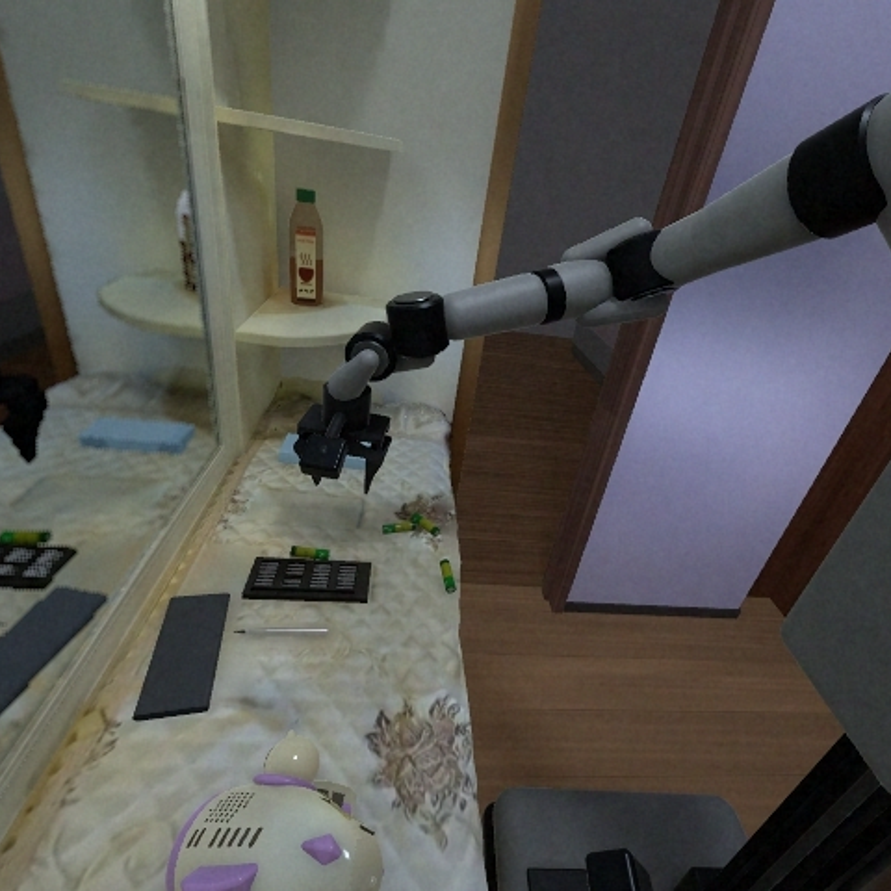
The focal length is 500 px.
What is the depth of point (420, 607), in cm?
62.4
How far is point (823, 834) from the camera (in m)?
0.56
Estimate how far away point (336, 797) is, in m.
0.41
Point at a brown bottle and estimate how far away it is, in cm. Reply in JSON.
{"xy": [309, 283], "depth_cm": 88.2}
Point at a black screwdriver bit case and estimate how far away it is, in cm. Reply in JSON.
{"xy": [309, 594], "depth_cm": 60.4}
